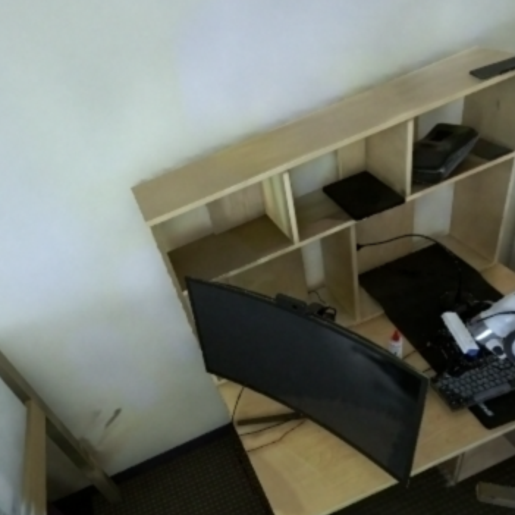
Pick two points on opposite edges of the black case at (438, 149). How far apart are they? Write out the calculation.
Real size ≈ 13.9 cm
Edge pixels: (425, 136), (456, 167)
Apparent size = √((456 − 425)² + (167 − 136)²) = 44 px
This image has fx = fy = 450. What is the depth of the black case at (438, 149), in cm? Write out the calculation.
Depth = focal length × real size ÷ apparent size = 450 × 13.9 ÷ 44 = 142.2 cm
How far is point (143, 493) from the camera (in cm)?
233.7
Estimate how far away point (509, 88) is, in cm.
140.6
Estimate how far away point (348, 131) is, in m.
1.306
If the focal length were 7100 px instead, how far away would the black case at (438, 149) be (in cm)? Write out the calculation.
Depth = focal length × real size ÷ apparent size = 7100 × 13.9 ÷ 44 = 2243.0 cm
